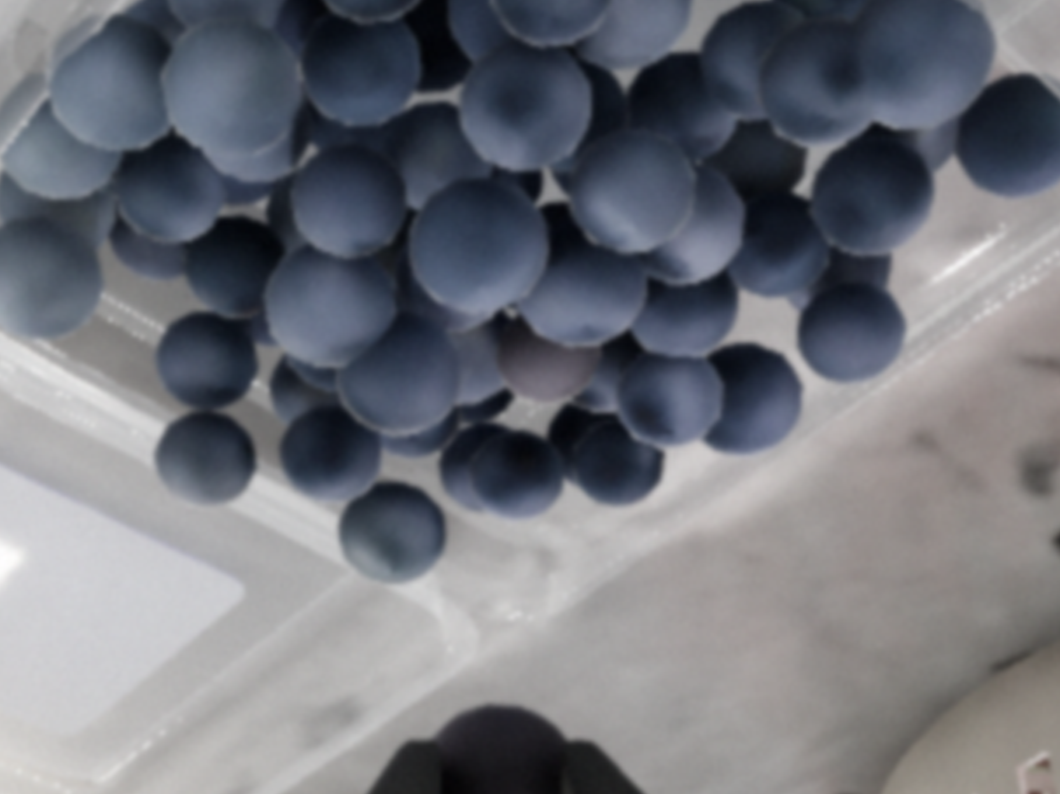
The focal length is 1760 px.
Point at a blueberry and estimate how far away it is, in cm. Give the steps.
Pixel: (862, 197)
Edge pixels: (812, 195), (933, 195)
Size in the image = 933 − 812 = 121 px
Physical size ≈ 1.3 cm
Distance = focal length × physical size ÷ size in the image = 1760 × 1.3 ÷ 121 = 18.9 cm
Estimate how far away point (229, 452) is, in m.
0.22
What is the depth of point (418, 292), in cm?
20.5
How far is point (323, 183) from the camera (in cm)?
19.2
